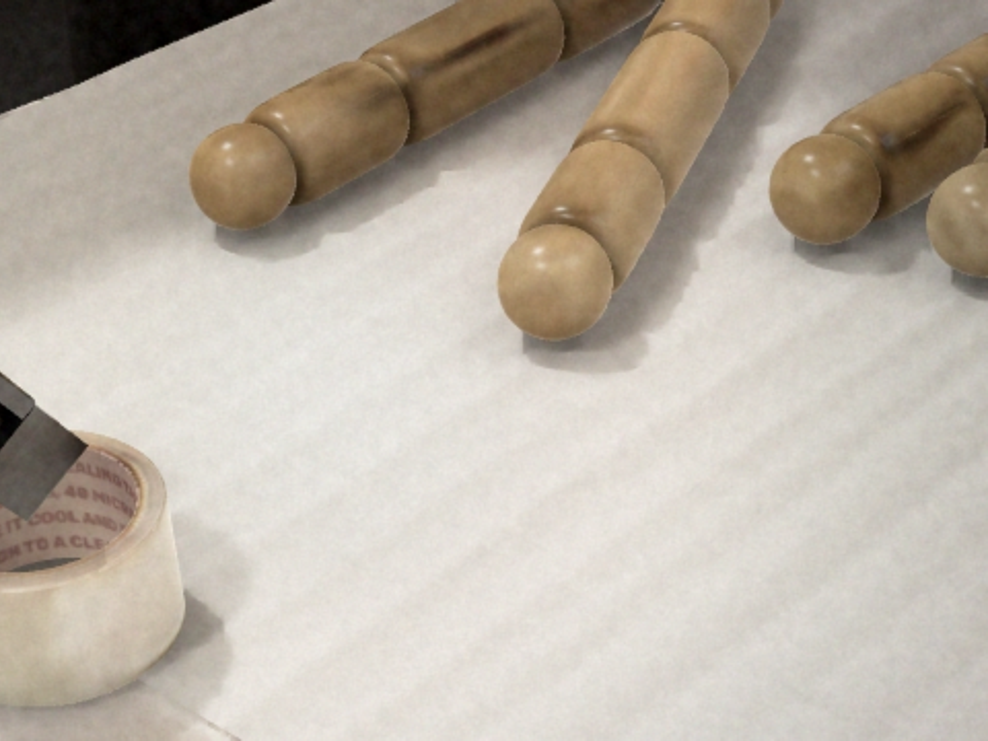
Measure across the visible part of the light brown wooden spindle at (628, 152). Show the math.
Physical size ≈ 4.7 cm
Edge pixels: (582, 126), (681, 182)
Size in the image = √((681 - 582)² + (182 - 126)²) = 114 px
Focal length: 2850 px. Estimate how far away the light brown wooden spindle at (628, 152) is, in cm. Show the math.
Depth = focal length · physical size / size in the image = 2850 · 4.7 / 114 = 117.5 cm
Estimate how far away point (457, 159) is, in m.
1.26
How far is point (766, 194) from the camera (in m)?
1.22
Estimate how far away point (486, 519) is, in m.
1.02
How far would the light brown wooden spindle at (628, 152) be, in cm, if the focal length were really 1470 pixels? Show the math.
Depth = focal length · physical size / size in the image = 1470 · 4.7 / 114 = 60.6 cm
